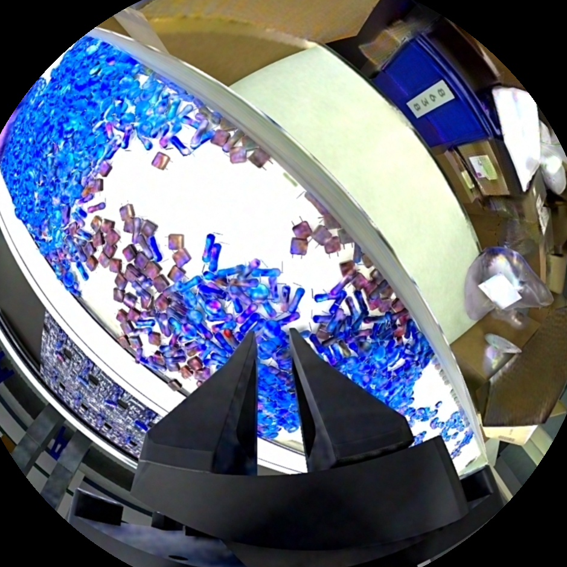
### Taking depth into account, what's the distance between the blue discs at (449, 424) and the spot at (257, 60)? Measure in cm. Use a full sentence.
The blue discs at (449, 424) and the spot at (257, 60) sit about 56 centimetres from each other.

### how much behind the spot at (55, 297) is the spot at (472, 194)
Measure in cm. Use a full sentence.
How much farther the spot at (472, 194) is than the spot at (55, 297) from the camera: 56 centimetres.

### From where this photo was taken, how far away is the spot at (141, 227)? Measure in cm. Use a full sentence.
Looking through the camera, the spot at (141, 227) is about 11 centimetres away.

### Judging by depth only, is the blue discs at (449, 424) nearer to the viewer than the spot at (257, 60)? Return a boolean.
False

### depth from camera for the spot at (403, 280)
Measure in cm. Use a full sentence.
The depth of the spot at (403, 280) is 10 centimetres.

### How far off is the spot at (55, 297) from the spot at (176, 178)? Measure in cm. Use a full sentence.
From the spot at (176, 178) to the spot at (55, 297) it is 16 centimetres.

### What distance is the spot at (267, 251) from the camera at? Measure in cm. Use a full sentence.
As far as I can tell, the spot at (267, 251) is 13 centimetres from the camera.

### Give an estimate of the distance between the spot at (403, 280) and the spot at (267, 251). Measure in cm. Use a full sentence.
The spot at (403, 280) and the spot at (267, 251) sit about 8 centimetres from each other.

